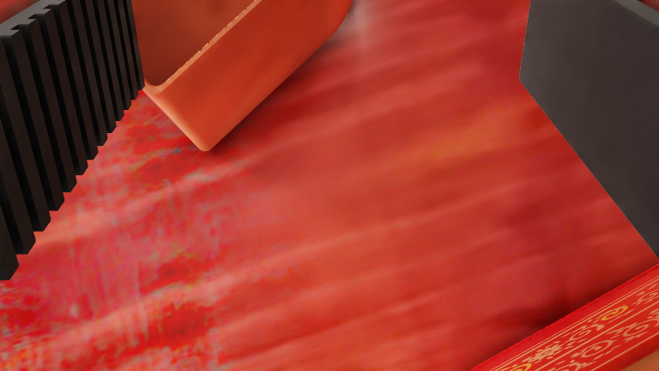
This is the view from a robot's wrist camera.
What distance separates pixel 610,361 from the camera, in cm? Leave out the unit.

13.8

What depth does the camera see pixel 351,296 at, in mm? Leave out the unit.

213

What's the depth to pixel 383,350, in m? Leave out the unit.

0.209

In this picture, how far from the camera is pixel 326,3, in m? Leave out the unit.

0.201

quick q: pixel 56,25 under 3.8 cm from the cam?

no

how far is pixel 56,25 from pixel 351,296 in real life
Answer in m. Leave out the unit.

0.157

